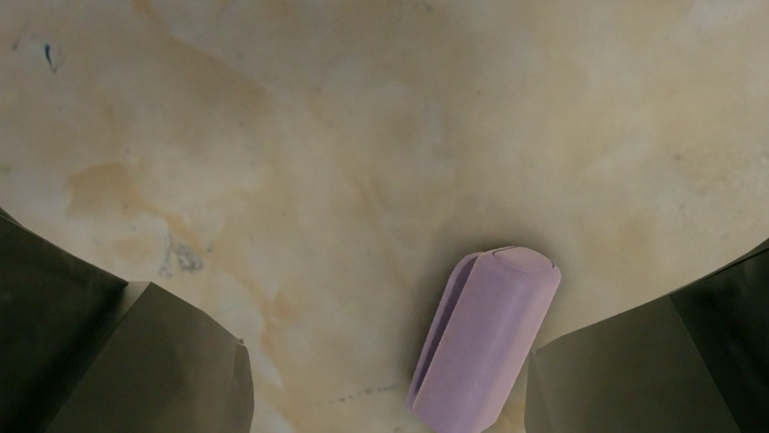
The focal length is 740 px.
The remaining forward travel before the fingers are even with the purple pen cap is 0.037 meters.
Aiming the tool tip at the point at column 153, row 74 without moving forward requires 0.055 meters to the left and 0.015 meters up.
Lining the jaws up with the point at column 530, row 127 requires a translation of 0.032 meters to the right and 0.008 meters up.
